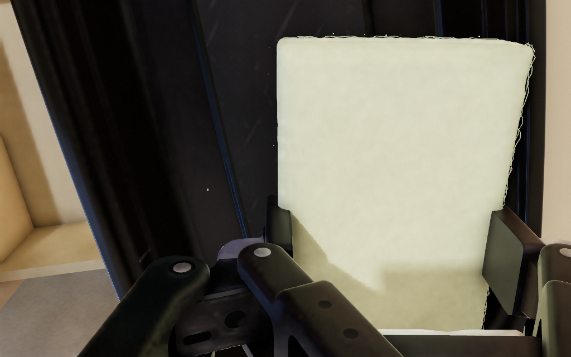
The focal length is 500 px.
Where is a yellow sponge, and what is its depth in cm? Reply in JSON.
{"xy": [424, 146], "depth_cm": 13.9}
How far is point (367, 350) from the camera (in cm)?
8.0
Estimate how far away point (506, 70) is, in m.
0.131
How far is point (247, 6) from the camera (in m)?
0.180
